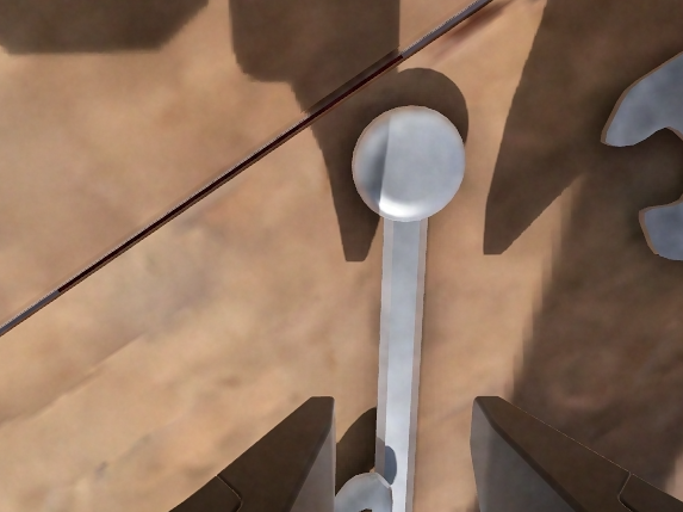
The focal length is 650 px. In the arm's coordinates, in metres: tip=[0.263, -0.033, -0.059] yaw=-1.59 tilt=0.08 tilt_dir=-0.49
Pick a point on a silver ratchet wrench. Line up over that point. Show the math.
Silver ratchet wrench: at (395, 177)
Where the gripper would land: (392, 379)
Error right in the image ~ 0.000 m
Error up in the image ~ 0.040 m
Image right, in the arm's axes = (cos(yaw), sin(yaw)) = (cos(-1.59), sin(-1.59)) = (-0.019, -1.000)
Image up, in the arm's axes = (-sin(yaw), cos(yaw)) = (1.000, -0.019)
Move = error right * image right + error up * image up = 0.000 * (-0.019, -1.000) + 0.040 * (1.000, -0.019) = (0.040, -0.001) m
Target = tip + move = (0.263, -0.033) + (0.040, -0.001) = (0.303, -0.034) m
Length of the move = sqrt(0.040**2 + (-0.001)**2) = 0.040 m
Already lined up (within 0.02 m)? 0.040 >= 0.02, so no
